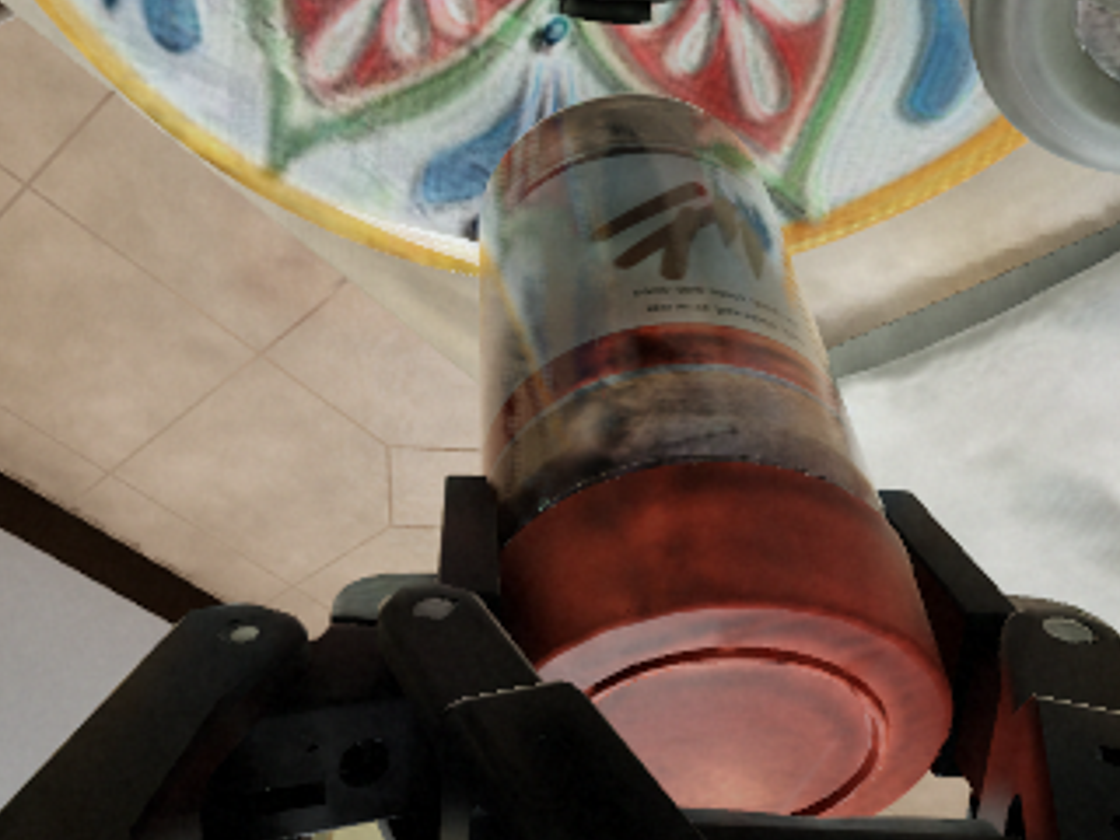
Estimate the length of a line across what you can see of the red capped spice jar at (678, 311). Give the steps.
True span: about 4.9 cm
Edges: (480, 328), (807, 301)
Apparent span = sqrt((807 - 480)^2 + (328 - 301)^2) = 328 px
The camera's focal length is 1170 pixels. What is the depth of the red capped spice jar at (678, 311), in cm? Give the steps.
Depth = focal length * true span / apparent span = 1170 * 4.9 / 328 = 17.5 cm
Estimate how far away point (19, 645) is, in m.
1.620
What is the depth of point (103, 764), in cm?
9.6
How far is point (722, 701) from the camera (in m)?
0.130
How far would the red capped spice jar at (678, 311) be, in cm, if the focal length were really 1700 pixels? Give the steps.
Depth = focal length * true span / apparent span = 1700 * 4.9 / 328 = 25.4 cm
